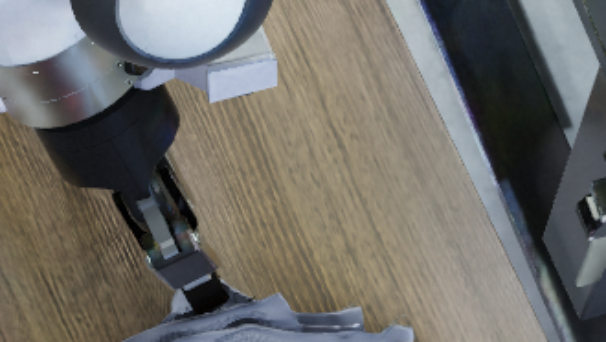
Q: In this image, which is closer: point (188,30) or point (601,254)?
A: point (188,30)
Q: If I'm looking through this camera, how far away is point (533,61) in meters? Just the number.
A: 2.71
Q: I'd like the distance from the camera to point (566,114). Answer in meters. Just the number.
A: 2.70
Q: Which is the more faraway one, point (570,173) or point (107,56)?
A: point (570,173)
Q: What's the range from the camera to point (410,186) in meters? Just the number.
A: 1.92
